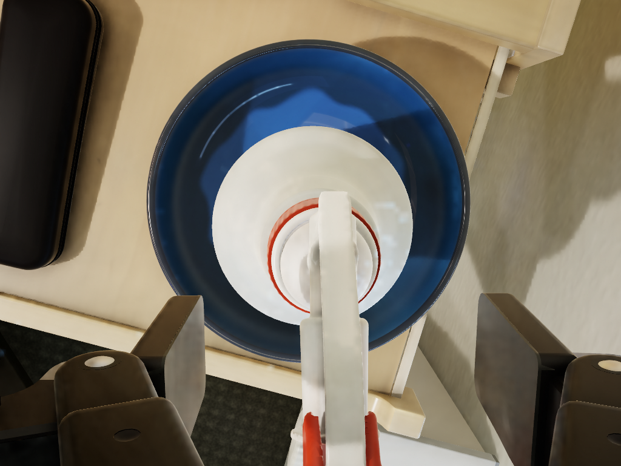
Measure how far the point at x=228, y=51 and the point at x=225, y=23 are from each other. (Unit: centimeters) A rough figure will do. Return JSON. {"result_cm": 2}
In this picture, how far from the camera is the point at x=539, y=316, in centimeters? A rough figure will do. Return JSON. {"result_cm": 56}
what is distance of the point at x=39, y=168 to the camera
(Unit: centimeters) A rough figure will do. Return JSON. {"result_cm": 40}
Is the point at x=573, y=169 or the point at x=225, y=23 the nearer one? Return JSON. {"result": "point at x=225, y=23"}
